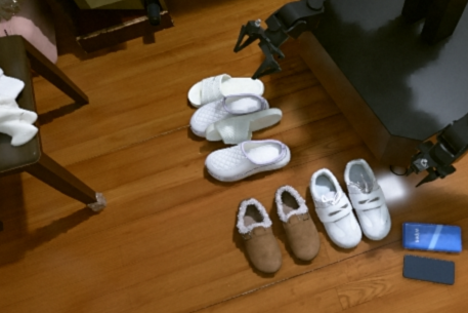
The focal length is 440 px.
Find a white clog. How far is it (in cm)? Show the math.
Position in the image: (253, 152)
Edge pixels: (207, 170), (287, 147)
Apparent span = sqrt((287 - 207)^2 + (170 - 147)^2) = 83 px
Physical span ≈ 26.5 cm
Distance from the camera = focal length * physical span / apparent span = 440 * 26.5 / 83 = 140.5 cm
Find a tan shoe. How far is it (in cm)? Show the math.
Position in the image: (260, 235)
Edge pixels: (244, 199), (273, 273)
Apparent span = sqrt((273 - 244)^2 + (273 - 199)^2) = 79 px
Physical span ≈ 23.6 cm
Distance from the camera = focal length * physical span / apparent span = 440 * 23.6 / 79 = 131.4 cm
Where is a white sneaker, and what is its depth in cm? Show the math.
Position in the image: (333, 211)
Edge pixels: (315, 172), (353, 247)
Apparent span = sqrt((353 - 315)^2 + (247 - 172)^2) = 84 px
Physical span ≈ 24.9 cm
Distance from the camera = focal length * physical span / apparent span = 440 * 24.9 / 84 = 130.4 cm
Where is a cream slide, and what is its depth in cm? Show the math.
Position in the image: (234, 129)
Edge pixels: (205, 137), (279, 120)
Apparent span = sqrt((279 - 205)^2 + (137 - 120)^2) = 76 px
Physical span ≈ 25.5 cm
Distance from the camera = focal length * physical span / apparent span = 440 * 25.5 / 76 = 147.6 cm
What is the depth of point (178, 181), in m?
1.458
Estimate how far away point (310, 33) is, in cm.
135.1
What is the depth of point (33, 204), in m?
1.461
